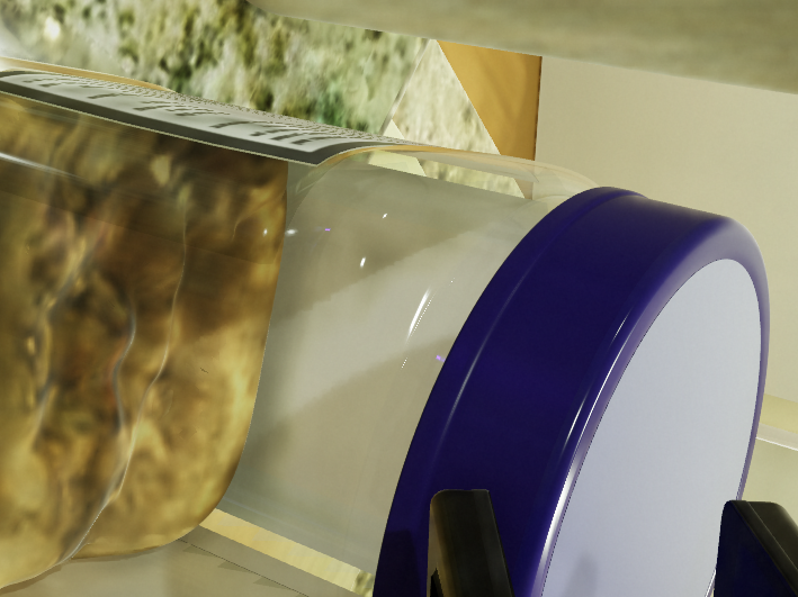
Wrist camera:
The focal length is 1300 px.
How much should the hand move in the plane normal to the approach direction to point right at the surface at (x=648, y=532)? Aligning the claw with the surface at (x=648, y=532) in the tool frame takes 1.7 centimeters right and 1.7 centimeters down.
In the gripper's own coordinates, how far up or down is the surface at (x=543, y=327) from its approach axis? Seen from the wrist camera, the surface at (x=543, y=327) sits off the gripper axis vertically, at 2.5 centimeters up.
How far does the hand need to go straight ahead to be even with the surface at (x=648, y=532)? In the gripper's forward direction, the gap from the tips to the surface at (x=648, y=532) measures 4.9 centimeters.
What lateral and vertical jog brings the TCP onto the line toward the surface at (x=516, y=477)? Pointing the fingers straight at the surface at (x=516, y=477) calls for a shift of 1.0 centimeters left and 0.7 centimeters up.
